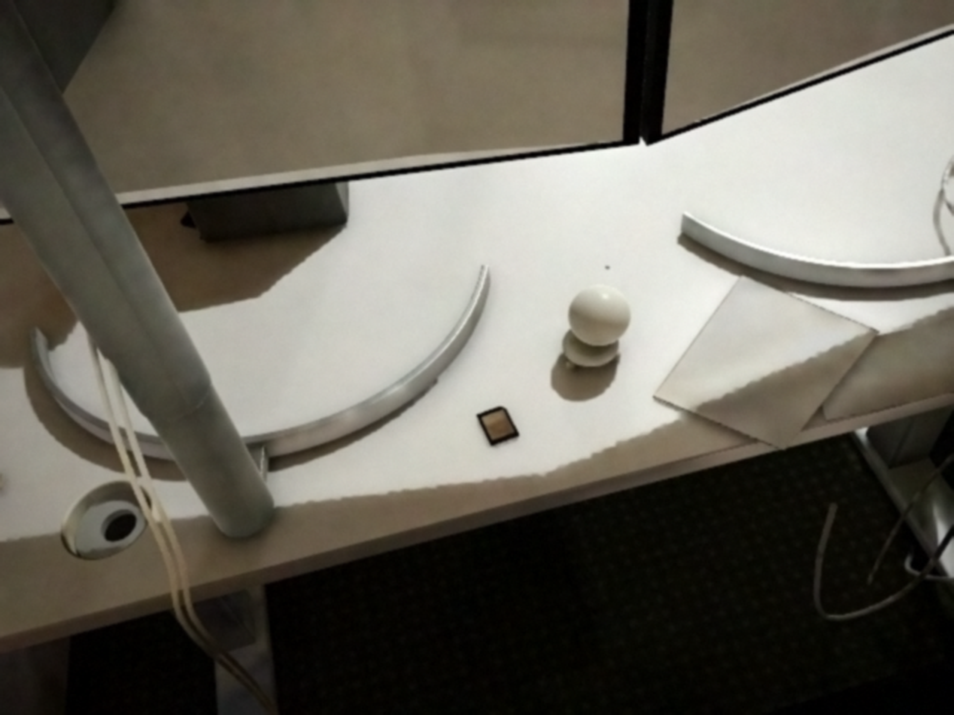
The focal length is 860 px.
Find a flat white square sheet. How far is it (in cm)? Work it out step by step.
Location: (796, 355)
Opposite edges: (708, 321), (821, 404)
Apparent size = √((821 − 708)² + (404 − 321)²) = 140 px
Actual size ≈ 11.3 cm
Depth = focal length × actual size / apparent size = 860 × 11.3 / 140 = 69.4 cm
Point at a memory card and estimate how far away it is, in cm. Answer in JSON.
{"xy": [495, 434], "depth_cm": 66.1}
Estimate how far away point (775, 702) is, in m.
1.274
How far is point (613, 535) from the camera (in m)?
1.475
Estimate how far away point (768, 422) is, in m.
0.639
